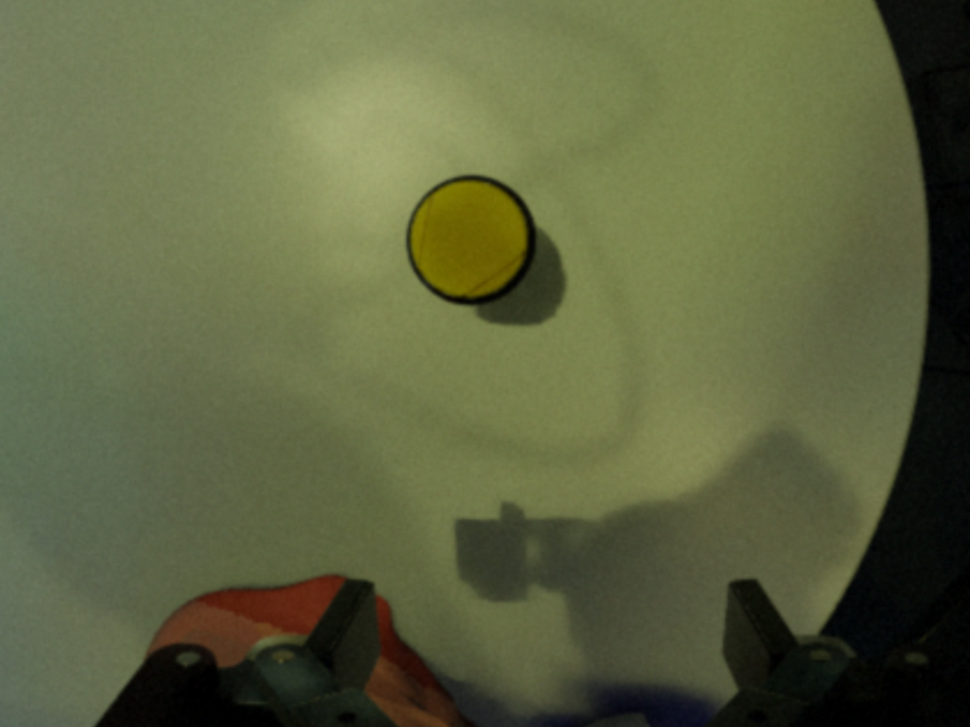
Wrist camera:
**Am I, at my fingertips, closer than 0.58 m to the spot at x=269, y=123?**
Yep.

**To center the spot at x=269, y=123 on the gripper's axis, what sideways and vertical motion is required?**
Left: 0.144 m / up: 0.162 m.

